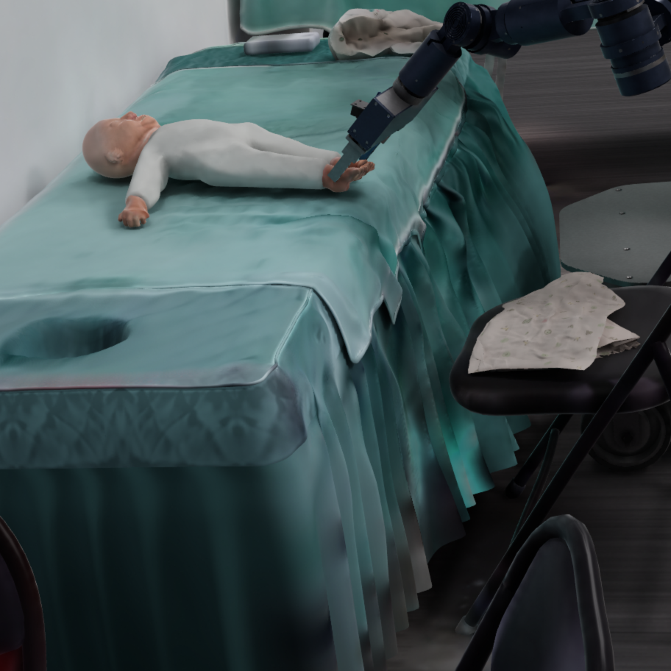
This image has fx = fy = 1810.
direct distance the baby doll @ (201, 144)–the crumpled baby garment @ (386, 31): 3.0 feet
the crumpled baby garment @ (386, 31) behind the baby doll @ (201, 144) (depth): 2.6 feet
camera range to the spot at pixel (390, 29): 12.0 feet
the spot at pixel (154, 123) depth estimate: 9.7 feet
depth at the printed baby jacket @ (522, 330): 9.1 feet
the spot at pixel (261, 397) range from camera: 7.2 feet
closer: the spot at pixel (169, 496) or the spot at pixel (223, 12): the spot at pixel (169, 496)
